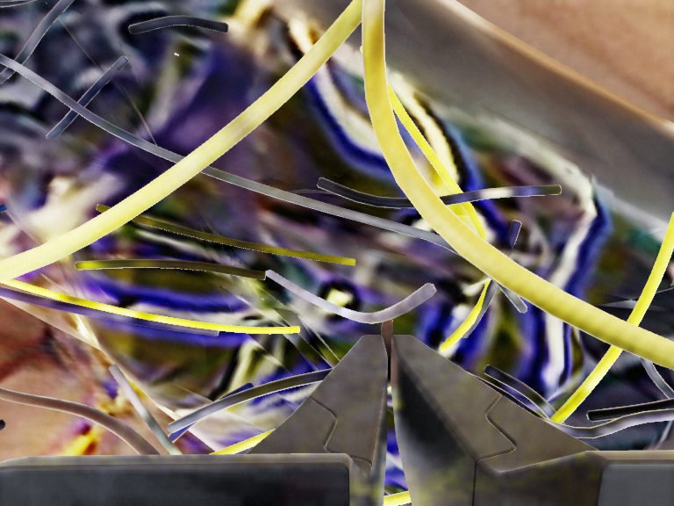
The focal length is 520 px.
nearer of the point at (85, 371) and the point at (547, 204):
the point at (547, 204)
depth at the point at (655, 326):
144 millimetres
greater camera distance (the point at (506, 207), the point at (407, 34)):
the point at (407, 34)
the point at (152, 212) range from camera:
135 millimetres
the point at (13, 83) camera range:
151 millimetres
